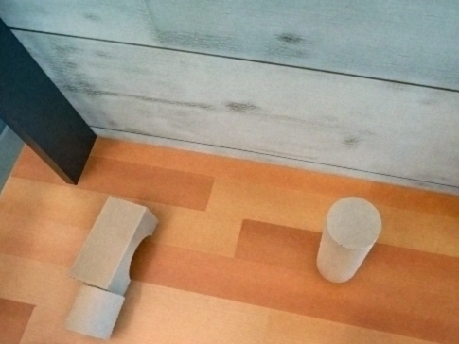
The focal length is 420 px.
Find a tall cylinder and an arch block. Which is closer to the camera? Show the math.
Tall cylinder: at (345, 257), depth ≈ 23.0 cm
Arch block: at (127, 223), depth ≈ 28.7 cm
Compare the depths: 23.0 < 28.7
Closer: tall cylinder
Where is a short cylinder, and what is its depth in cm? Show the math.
Position in the image: (99, 310)
Edges: (73, 305), (116, 319)
Apparent size = √((116 − 73)² + (319 − 305)²) = 45 px
Actual size ≈ 2.8 cm
Distance = focal length × actual size ÷ apparent size = 420 × 2.8 ÷ 45 = 26.1 cm
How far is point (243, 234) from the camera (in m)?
0.312
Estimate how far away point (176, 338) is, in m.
0.284
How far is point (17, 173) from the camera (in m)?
0.337
